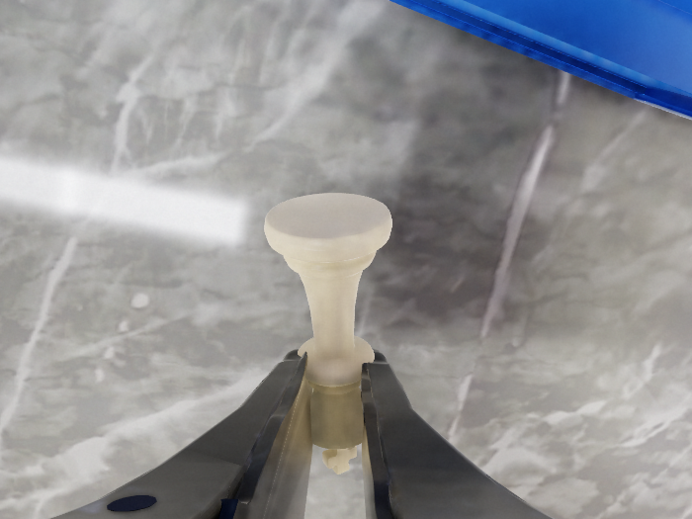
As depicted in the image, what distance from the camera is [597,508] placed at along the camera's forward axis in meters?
0.215

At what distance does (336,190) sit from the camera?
17.2cm

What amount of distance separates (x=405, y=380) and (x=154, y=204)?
9.1 centimetres

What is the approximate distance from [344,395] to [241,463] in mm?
53

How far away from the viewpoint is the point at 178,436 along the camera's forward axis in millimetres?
202

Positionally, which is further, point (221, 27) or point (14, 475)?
point (14, 475)

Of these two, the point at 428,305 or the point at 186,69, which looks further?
the point at 428,305

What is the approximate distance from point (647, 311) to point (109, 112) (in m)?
0.162

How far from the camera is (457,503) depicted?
0.233ft

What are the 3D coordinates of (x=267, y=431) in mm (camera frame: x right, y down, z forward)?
(-12, 26, 94)

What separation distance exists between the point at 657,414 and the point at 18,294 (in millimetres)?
198

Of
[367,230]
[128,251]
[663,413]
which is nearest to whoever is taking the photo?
[367,230]

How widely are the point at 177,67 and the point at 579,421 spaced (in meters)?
0.160

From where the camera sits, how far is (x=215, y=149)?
6.58 inches

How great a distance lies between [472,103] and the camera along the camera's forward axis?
0.163 m

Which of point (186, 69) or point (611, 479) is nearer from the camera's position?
point (186, 69)

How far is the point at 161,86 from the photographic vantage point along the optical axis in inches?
6.33

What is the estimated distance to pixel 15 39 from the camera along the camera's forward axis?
156mm

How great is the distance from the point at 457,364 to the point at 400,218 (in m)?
0.050

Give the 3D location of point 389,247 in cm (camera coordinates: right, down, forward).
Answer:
(1.2, -0.3, 17.8)

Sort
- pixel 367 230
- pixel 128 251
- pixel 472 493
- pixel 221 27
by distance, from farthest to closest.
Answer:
pixel 128 251 > pixel 221 27 > pixel 367 230 > pixel 472 493

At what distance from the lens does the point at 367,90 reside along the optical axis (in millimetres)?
162

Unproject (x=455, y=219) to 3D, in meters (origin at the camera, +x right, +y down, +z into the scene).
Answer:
(0.030, -0.011, 0.175)
